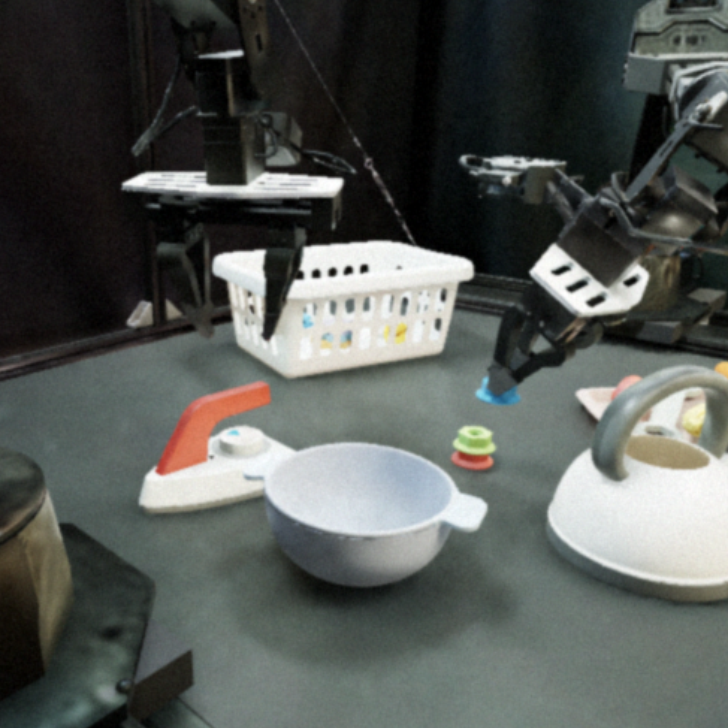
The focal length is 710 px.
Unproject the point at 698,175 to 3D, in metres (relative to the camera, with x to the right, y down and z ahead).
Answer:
(0.485, -0.275, 1.129)

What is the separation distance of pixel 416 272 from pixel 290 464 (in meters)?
0.383

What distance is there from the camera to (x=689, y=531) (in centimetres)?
43.9

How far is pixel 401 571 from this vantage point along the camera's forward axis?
412 mm

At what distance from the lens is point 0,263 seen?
2.434 ft

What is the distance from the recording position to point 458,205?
1.313 metres

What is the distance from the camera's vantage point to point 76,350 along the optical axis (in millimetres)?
815

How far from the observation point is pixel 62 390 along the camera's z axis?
2.381 feet

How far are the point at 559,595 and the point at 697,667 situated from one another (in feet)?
0.257

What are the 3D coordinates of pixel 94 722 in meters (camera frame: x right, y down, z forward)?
(-0.112, 0.148, 0.278)

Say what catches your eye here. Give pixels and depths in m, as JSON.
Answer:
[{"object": "white basket", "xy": [417, 280], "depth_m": 0.807}, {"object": "bowl", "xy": [358, 498], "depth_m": 0.501}, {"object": "white kettle", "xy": [649, 525], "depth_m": 0.442}]

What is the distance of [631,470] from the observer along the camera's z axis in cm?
46.1

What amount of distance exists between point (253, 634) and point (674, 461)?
324mm

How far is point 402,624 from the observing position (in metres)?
0.406
